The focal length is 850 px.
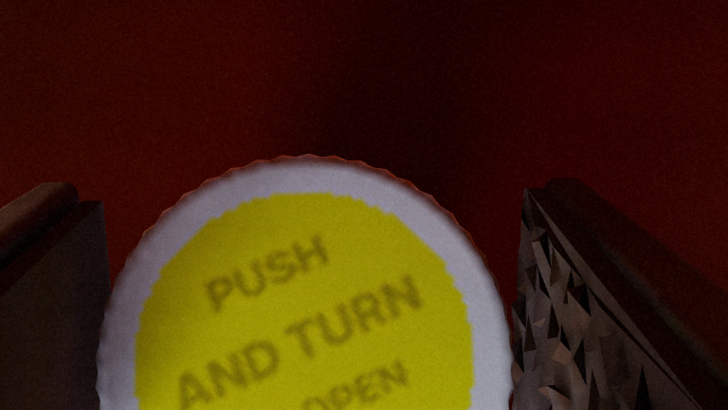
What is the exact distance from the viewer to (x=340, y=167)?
77mm

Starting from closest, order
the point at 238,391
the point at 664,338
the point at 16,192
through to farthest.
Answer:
the point at 664,338 → the point at 238,391 → the point at 16,192

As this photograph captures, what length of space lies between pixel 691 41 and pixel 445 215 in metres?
0.135

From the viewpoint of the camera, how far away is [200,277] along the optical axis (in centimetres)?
7.5

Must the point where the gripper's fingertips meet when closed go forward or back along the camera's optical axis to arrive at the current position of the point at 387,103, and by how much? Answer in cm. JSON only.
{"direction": "forward", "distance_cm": 9.8}

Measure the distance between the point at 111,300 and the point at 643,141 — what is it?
140mm

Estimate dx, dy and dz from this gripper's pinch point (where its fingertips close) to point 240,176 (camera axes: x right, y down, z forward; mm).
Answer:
(-6, -13, -11)

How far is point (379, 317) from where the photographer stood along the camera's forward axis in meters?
0.075

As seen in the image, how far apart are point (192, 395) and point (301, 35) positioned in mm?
126

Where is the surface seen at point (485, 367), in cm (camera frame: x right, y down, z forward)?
(1.1, 1.4, 7.4)

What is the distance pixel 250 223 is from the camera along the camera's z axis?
0.248 ft

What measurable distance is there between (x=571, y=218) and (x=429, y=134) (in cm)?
11.3

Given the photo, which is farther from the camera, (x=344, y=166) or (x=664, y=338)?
(x=344, y=166)

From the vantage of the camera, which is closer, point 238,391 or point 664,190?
point 238,391

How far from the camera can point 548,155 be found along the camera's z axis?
18.4 cm

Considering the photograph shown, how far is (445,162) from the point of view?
18.3 centimetres

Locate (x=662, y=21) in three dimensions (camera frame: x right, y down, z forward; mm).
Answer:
(67, -41, 189)

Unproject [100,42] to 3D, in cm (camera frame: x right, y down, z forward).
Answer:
(-5.8, -3.6, 18.7)

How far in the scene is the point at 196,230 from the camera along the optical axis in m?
0.076

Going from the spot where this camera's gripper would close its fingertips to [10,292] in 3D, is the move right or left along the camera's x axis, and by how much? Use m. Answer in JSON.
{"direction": "left", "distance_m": 0.020}

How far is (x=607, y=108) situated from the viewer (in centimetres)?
18.6

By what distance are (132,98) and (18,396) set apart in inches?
5.18

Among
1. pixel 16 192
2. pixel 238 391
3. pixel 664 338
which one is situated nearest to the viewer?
pixel 664 338

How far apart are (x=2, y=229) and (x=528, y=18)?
5.68 inches

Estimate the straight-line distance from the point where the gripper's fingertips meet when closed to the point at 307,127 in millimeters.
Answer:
101

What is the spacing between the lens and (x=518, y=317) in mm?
83
